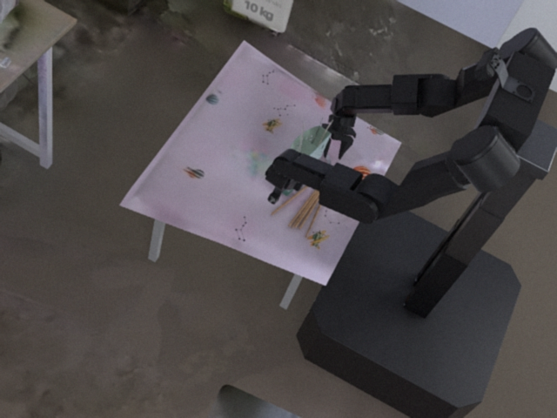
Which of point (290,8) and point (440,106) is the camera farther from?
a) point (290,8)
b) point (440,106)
a)
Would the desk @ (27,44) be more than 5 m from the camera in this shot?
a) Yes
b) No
b)
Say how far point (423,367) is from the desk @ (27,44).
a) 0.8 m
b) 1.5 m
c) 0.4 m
b)
